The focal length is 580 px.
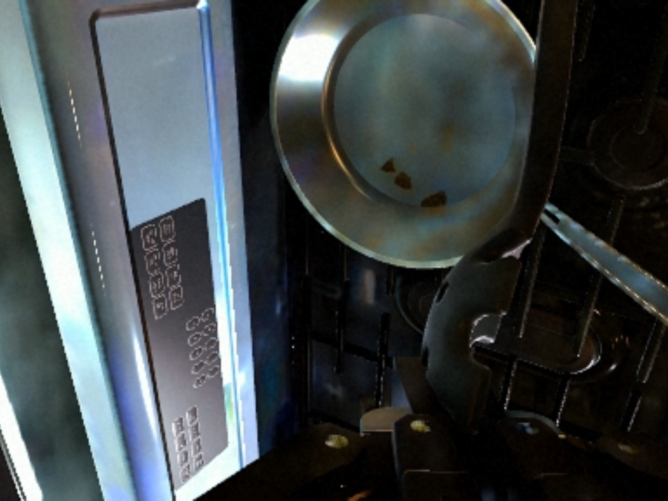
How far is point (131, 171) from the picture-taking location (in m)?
0.461

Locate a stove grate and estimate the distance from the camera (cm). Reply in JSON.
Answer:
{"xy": [310, 413], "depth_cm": 82.5}

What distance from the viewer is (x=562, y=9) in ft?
0.610

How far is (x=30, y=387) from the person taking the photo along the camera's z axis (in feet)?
2.030

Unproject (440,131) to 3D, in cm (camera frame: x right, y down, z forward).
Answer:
(10.0, -11.1, 54.2)

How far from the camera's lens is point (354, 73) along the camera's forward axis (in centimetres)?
56.1

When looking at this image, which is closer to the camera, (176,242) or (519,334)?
(176,242)

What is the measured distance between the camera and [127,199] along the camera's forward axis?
46.7 centimetres

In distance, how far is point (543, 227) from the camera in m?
0.541

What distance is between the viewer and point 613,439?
11.6 centimetres

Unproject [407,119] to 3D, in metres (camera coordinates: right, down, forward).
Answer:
(0.070, -0.125, 0.554)

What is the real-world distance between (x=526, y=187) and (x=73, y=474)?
2.360ft

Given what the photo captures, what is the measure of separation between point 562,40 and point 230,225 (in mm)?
425

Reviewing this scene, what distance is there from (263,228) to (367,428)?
53.8 cm

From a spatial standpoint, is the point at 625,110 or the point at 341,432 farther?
the point at 625,110

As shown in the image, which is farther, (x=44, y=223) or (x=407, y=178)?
(x=407, y=178)

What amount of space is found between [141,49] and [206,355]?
1.022 feet

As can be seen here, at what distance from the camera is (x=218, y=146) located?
524mm
